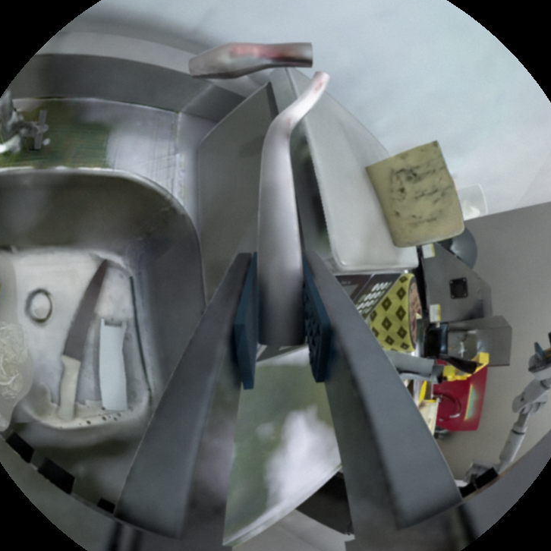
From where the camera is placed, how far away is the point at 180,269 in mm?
289

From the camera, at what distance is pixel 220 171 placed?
224mm

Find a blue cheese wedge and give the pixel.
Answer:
[404,177]

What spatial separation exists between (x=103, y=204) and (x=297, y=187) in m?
0.262

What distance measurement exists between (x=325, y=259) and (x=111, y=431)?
1.621 ft

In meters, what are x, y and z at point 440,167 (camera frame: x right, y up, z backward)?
(0.168, 0.111, -0.170)

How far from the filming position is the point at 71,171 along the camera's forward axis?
157 mm

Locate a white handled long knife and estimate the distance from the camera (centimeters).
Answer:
(73, 342), 28.7 centimeters

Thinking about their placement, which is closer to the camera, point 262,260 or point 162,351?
point 262,260

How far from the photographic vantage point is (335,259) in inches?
5.67

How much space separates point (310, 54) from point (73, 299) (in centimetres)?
48.7

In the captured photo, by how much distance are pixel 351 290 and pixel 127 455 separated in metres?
0.447

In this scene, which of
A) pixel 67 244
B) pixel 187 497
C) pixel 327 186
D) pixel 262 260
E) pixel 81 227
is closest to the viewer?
pixel 187 497

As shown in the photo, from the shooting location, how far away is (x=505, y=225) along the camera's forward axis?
88.8cm

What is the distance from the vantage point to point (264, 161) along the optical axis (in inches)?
2.95

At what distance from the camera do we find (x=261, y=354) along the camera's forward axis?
0.756 ft

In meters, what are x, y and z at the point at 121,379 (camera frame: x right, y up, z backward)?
(-0.288, -0.192, -0.325)

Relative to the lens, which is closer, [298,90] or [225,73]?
[225,73]

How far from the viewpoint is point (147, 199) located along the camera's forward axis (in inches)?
9.82
